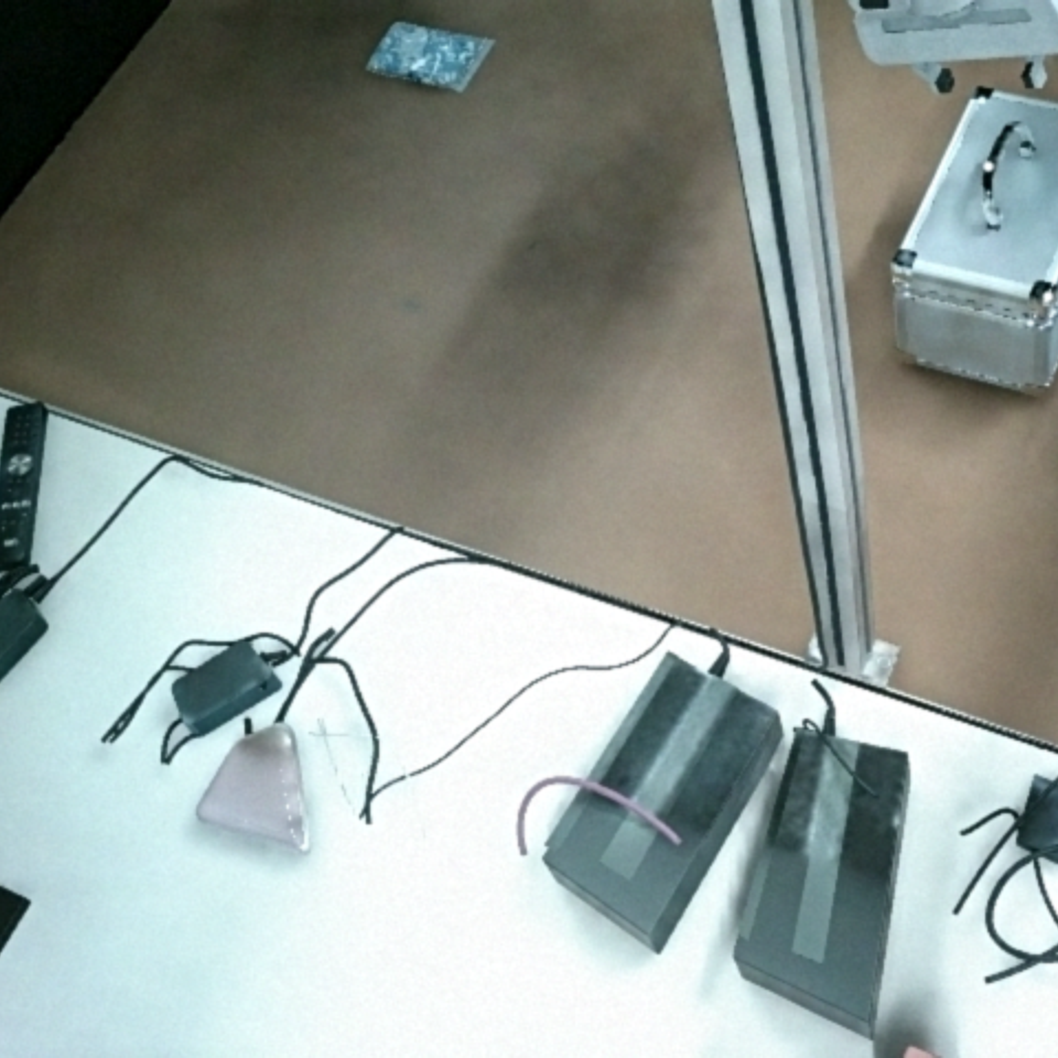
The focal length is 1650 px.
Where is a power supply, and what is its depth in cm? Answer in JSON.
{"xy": [664, 739], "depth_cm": 148.0}
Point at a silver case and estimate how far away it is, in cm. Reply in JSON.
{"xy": [973, 285], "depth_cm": 155.6}
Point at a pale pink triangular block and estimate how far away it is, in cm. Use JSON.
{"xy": [241, 796], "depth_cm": 155.6}
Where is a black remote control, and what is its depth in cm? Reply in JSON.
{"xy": [29, 457], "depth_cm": 183.3}
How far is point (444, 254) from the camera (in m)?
1.905
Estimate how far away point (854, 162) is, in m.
1.868
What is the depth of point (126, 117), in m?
2.123
